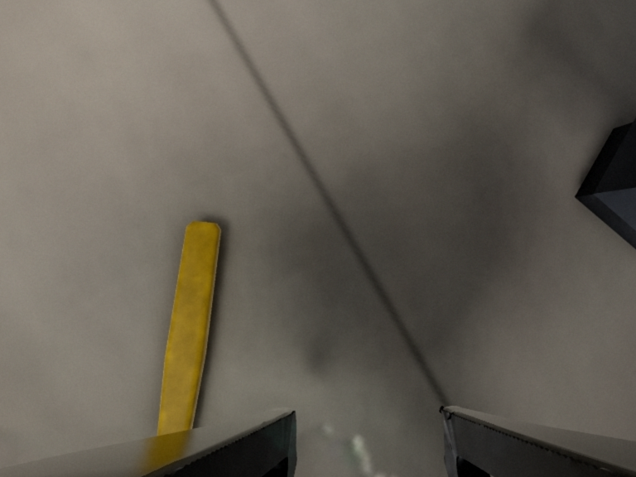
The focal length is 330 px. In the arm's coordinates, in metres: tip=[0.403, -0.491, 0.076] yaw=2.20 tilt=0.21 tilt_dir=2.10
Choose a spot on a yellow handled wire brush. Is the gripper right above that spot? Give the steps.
Yellow handled wire brush: pixel (194, 330)
Where the gripper would land: (350, 386)
Gap right in the image ≈ -0.050 m
Gap up in the image ≈ 0.024 m
Image right, in the arm's axes = (cos(yaw), sin(yaw)) = (cos(2.20), sin(2.20)) = (-0.589, 0.808)
Image up, in the arm's axes = (-sin(yaw), cos(yaw)) = (-0.808, -0.589)
Move = gap right × image right + gap up × image up = -0.050 × (-0.589, 0.808) + 0.024 × (-0.808, -0.589) = (0.010, -0.055) m
Target = tip + move = (0.403, -0.491) + (0.010, -0.055) = (0.413, -0.546) m
Distance to move = √(0.010² + (-0.055)²) = 0.056 m
Lined up (within 0.02 m)? 0.056 ≥ 0.02, so no
